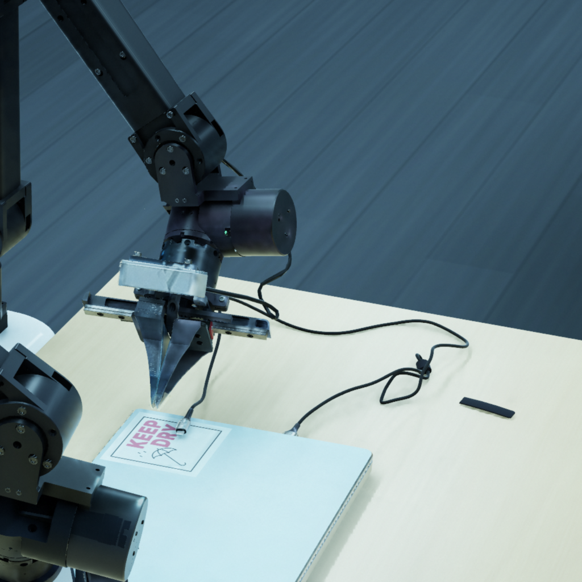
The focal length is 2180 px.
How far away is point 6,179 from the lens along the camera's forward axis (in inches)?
81.22

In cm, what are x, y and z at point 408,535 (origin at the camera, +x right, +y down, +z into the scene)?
(10.0, 20.6, 184.2)

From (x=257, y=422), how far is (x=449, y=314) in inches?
74.07

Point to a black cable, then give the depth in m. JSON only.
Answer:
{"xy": [425, 366], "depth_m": 2.055}

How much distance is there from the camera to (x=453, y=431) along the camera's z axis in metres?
2.000

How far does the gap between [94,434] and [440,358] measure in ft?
1.182

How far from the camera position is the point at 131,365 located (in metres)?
2.102

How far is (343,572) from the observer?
1790 mm

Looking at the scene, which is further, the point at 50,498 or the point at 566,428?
the point at 566,428

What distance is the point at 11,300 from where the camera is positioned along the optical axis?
3.881m

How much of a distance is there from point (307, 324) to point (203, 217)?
0.246 metres

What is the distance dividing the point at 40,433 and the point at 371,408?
630mm

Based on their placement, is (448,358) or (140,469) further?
(448,358)

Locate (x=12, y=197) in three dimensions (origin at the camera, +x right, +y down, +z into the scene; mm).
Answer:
(-264, -89, 2073)

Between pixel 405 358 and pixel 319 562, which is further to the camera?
pixel 405 358

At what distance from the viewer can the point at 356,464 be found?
1901 mm

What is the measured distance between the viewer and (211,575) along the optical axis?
1.742 m

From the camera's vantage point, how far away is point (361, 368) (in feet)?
6.908
